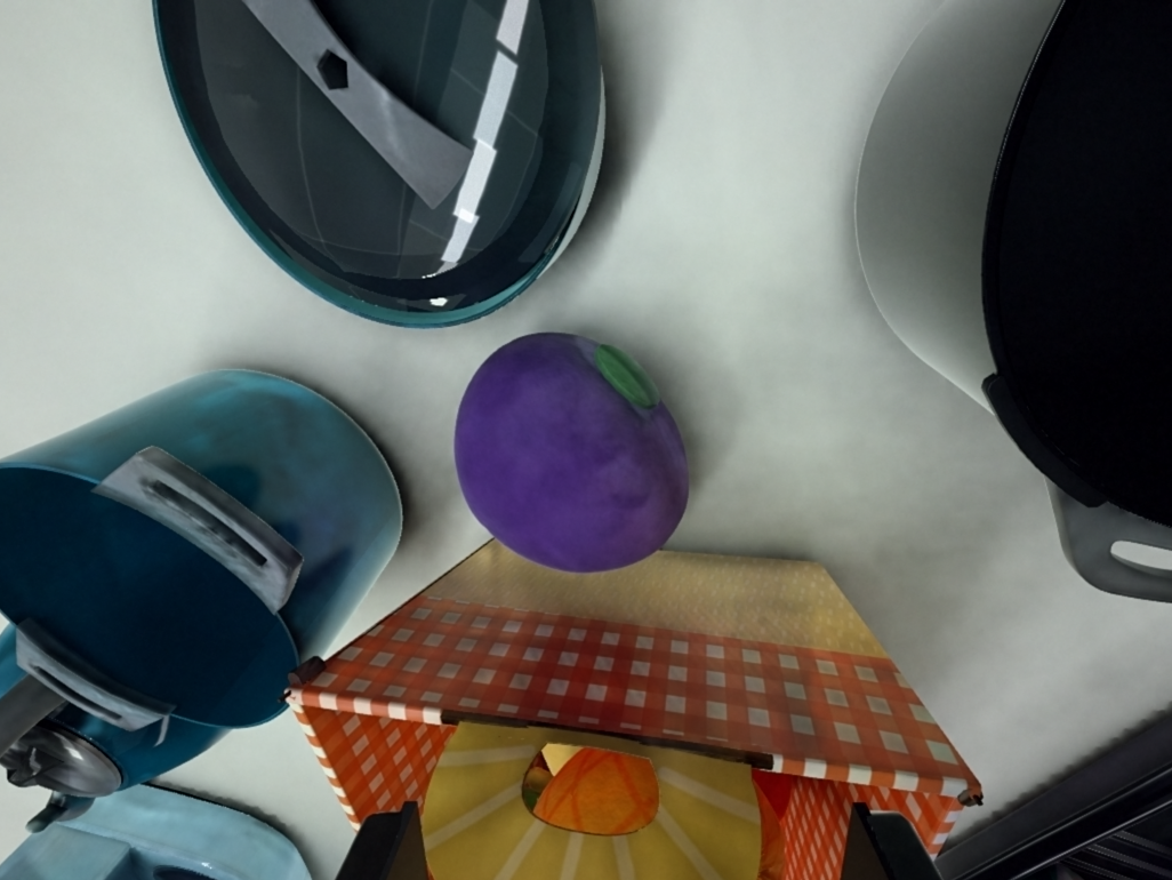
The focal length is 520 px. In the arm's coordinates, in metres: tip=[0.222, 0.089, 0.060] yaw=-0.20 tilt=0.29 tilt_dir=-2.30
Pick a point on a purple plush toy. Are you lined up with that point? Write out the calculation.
Purple plush toy: pixel (595, 448)
Going straight down, the gripper lands at: (670, 516)
Error right in the image ≈ -0.021 m
Error up in the image ≈ 0.025 m
Image right, in the arm's axes = (cos(yaw), sin(yaw)) = (cos(-0.20), sin(-0.20)) = (0.980, -0.199)
Image up, in the arm's axes = (-sin(yaw), cos(yaw)) = (0.199, 0.980)
Move = error right × image right + error up × image up = -0.021 × (0.980, -0.199) + 0.025 × (0.199, 0.980) = (-0.016, 0.029) m
Goal = tip + move = (0.222, 0.089) + (-0.016, 0.029) = (0.206, 0.118) m
Length of the move = √((-0.016)² + 0.029²) = 0.033 m
Lined up (within 0.02 m)? 0.033 ≥ 0.02, so no
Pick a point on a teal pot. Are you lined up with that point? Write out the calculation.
Teal pot: pixel (127, 532)
Going straight down, the gripper lands at: (670, 516)
Error right in the image ≈ -0.222 m
Error up in the image ≈ -0.042 m
Image right, in the arm's axes = (cos(yaw), sin(yaw)) = (cos(-0.20), sin(-0.20)) = (0.980, -0.199)
Image up, in the arm's axes = (-sin(yaw), cos(yaw)) = (0.199, 0.980)
Move = error right × image right + error up × image up = -0.222 × (0.980, -0.199) + (-0.042) × (0.199, 0.980) = (-0.226, 0.003) m
Goal = tip + move = (0.222, 0.089) + (-0.226, 0.003) = (-0.004, 0.092) m
Length of the move = √((-0.226)² + 0.003²) = 0.226 m
Lined up (within 0.02 m)? 0.226 ≥ 0.02, so no
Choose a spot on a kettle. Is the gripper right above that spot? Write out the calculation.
Kettle: pixel (61, 746)
Going straight down, the gripper lands at: (670, 516)
Error right in the image ≈ -0.268 m
Error up in the image ≈ -0.141 m
Image right, in the arm's axes = (cos(yaw), sin(yaw)) = (cos(-0.20), sin(-0.20)) = (0.980, -0.199)
Image up, in the arm's axes = (-sin(yaw), cos(yaw)) = (0.199, 0.980)
Move = error right × image right + error up × image up = -0.268 × (0.980, -0.199) + (-0.141) × (0.199, 0.980) = (-0.291, -0.085) m
Goal = tip + move = (0.222, 0.089) + (-0.291, -0.085) = (-0.069, 0.004) m
Length of the move = √((-0.291)² + (-0.085)²) = 0.303 m
Lined up (within 0.02 m)? 0.303 ≥ 0.02, so no
